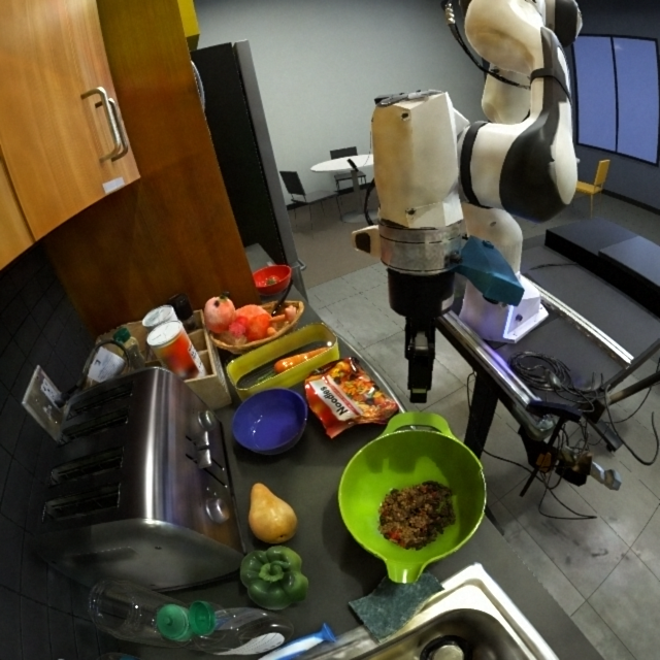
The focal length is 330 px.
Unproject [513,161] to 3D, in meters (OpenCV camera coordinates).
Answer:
(0.163, -0.150, 0.237)

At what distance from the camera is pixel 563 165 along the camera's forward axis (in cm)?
21.7

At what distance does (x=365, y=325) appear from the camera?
2231 mm

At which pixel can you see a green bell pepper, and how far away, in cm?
(275, 591), 29.0 cm

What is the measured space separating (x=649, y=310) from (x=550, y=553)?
37.40 inches

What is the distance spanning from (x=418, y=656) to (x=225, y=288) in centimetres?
90.8

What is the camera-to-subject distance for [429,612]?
0.965 ft

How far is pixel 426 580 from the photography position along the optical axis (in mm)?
320

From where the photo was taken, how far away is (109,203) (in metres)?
0.610

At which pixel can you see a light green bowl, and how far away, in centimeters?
(369, 487), 44.1 centimeters

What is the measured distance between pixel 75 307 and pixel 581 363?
1178 mm

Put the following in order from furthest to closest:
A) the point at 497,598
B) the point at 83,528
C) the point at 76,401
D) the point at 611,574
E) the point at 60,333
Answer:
the point at 611,574 > the point at 60,333 > the point at 76,401 > the point at 497,598 > the point at 83,528

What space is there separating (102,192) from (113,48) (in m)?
0.508

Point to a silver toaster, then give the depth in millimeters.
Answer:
[156,525], 264 millimeters

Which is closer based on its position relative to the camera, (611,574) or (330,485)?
(330,485)

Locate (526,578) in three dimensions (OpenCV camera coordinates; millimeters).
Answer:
(259, 327, 294)

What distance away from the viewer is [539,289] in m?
0.708

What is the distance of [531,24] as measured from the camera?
0.210 m

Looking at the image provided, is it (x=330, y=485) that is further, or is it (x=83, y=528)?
(x=330, y=485)

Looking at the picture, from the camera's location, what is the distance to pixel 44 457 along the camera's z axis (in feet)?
1.222

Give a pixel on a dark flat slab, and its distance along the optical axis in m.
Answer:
(636, 257), 0.635 m
